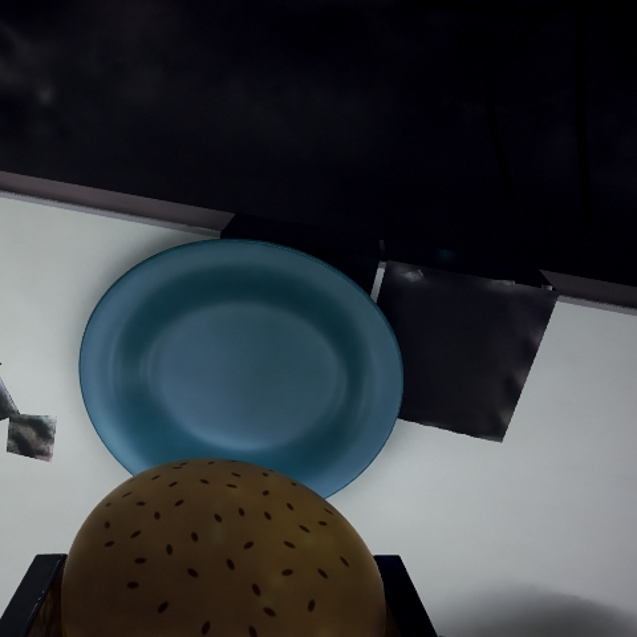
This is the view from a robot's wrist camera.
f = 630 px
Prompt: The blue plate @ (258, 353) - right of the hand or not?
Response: yes

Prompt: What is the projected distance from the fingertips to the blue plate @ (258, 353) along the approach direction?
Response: 2.2 inches

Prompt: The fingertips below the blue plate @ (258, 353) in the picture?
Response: yes

